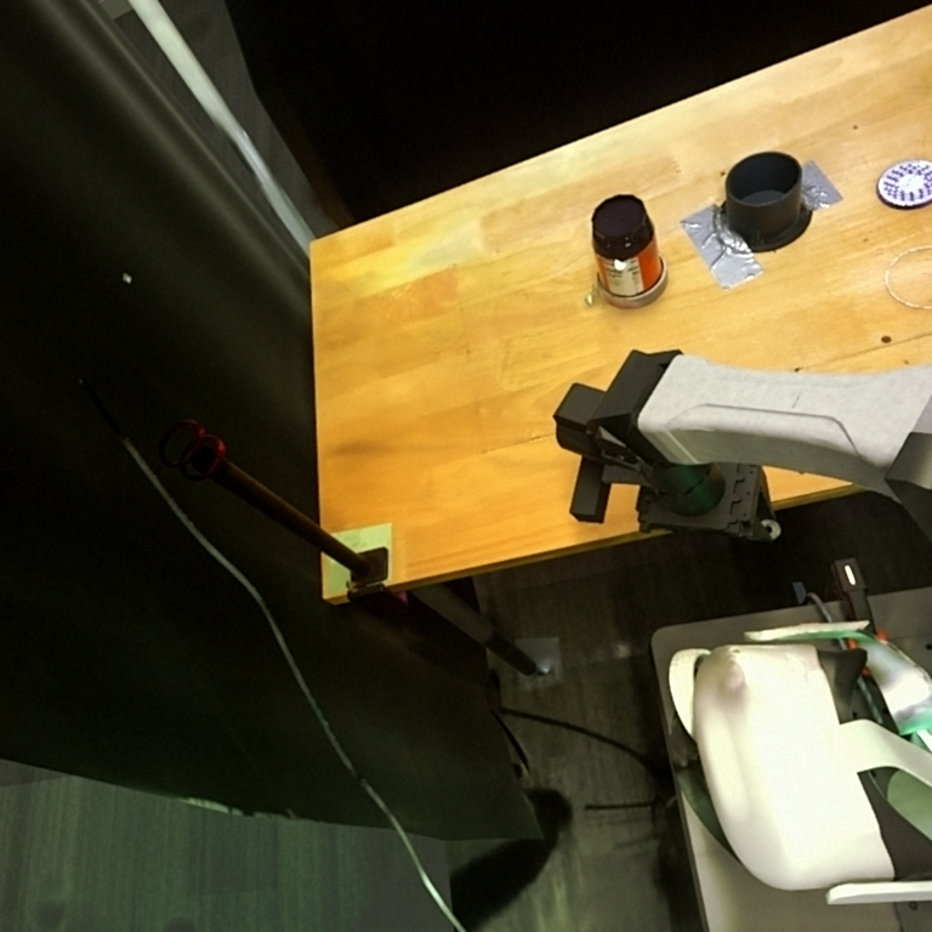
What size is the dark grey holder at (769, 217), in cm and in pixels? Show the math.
True size ≈ 11.4 cm
Opposite edges: (740, 161), (797, 239)
Size in pixels = √((797 − 740)² + (239 − 161)²) = 97 px
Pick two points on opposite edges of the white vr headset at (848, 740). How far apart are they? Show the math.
True size ≈ 20.2 cm
Opposite edges: (848, 622), (848, 902)
Size in pixels = 902 − 622 = 280 px
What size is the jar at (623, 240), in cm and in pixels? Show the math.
True size ≈ 12.4 cm
Opposite edges: (616, 194), (632, 297)
Size in pixels = √((632 − 616)² + (297 − 194)²) = 104 px
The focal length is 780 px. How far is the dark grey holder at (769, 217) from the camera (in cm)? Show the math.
Distance from the camera = focal length × true size / size in pixels = 780 × 11.4 / 97 = 91.7 cm
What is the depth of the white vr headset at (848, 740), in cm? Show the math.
Distance from the camera = focal length × true size / size in pixels = 780 × 20.2 / 280 = 56.3 cm
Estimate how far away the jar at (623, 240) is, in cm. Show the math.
Distance from the camera = focal length × true size / size in pixels = 780 × 12.4 / 104 = 93.0 cm
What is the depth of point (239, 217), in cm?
119.5
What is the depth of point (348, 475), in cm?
103.9
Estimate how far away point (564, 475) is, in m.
0.92
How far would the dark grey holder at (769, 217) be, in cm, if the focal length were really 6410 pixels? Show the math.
Distance from the camera = focal length × true size / size in pixels = 6410 × 11.4 / 97 = 753.3 cm
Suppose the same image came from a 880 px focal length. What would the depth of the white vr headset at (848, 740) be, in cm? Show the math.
Distance from the camera = focal length × true size / size in pixels = 880 × 20.2 / 280 = 63.5 cm
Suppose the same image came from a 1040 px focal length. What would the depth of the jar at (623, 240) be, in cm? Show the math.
Distance from the camera = focal length × true size / size in pixels = 1040 × 12.4 / 104 = 124.0 cm
